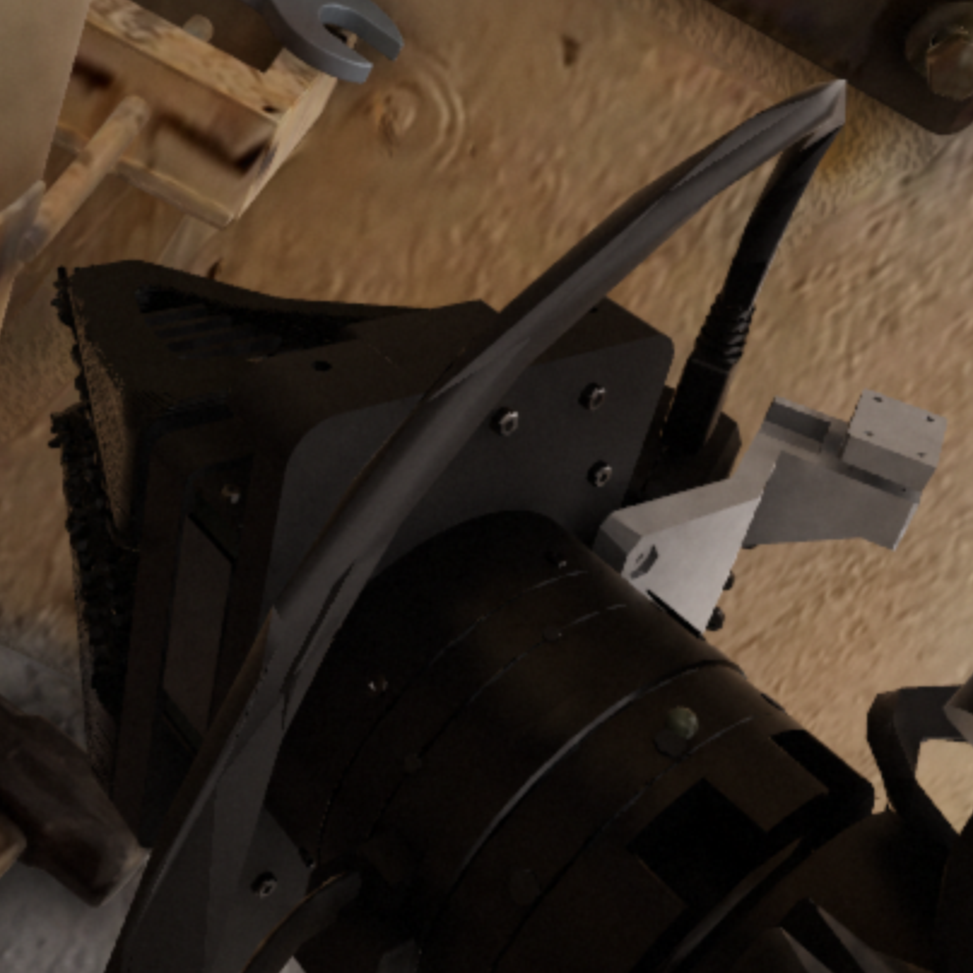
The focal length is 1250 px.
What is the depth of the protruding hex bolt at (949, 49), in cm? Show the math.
Actual span ~ 2.3 cm
Endpoints: (942, 95), (957, 0)
Apparent span = sqrt((957 - 942)**2 + (95 - 0)**2) = 96 px
Depth = focal length * actual span / apparent span = 1250 * 2.3 / 96 = 29.9 cm
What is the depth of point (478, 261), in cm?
37.4
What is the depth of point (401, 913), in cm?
14.0
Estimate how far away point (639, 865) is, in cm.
12.7
